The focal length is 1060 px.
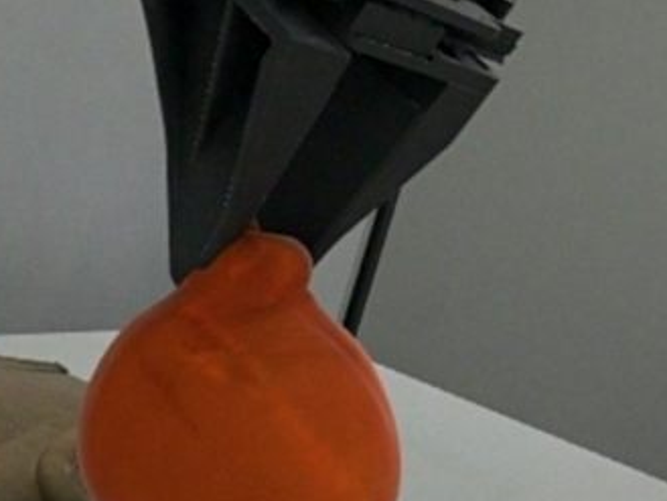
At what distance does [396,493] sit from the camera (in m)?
0.268

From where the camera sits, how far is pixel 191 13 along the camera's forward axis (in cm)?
27.4

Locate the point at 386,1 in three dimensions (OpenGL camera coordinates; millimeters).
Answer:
(12, 57, -244)

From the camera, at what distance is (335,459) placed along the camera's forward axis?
24.7 centimetres

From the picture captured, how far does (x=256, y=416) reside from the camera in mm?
243

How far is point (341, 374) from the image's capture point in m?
0.258

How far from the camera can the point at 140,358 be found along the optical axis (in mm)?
253

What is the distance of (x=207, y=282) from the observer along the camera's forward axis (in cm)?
26.3

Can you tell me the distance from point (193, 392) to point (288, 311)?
0.034 meters

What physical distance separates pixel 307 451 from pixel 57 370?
16.86 inches

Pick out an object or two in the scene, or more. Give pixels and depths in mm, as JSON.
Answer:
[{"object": "orange fruit", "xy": [297, 406], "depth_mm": 247}]

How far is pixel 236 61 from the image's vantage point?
0.829 feet

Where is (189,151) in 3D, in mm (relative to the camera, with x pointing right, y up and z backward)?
(-37, 26, -272)
